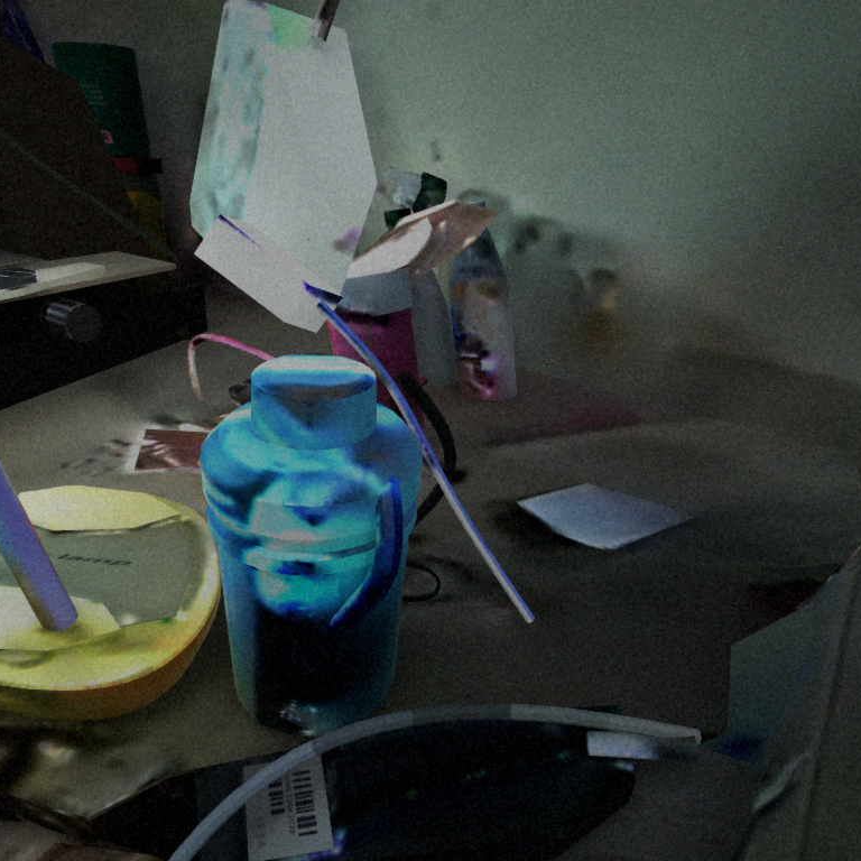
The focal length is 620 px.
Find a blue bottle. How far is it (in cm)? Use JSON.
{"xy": [333, 529], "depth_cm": 21.5}
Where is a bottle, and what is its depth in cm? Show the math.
Pixel: (485, 362)
Edge pixels: (451, 317), (511, 312)
Size in the image = sqrt((511 - 451)^2 + (317 - 312)^2) = 60 px
Physical size ≈ 5.8 cm
Depth = focal length * physical size / size in the image = 620 * 5.8 / 60 = 59.9 cm
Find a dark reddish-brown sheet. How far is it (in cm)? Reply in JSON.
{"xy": [156, 454], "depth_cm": 46.9}
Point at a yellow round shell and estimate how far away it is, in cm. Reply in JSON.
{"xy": [29, 565], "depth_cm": 24.6}
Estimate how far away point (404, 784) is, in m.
0.234
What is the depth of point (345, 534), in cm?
21.8
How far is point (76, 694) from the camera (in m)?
0.248
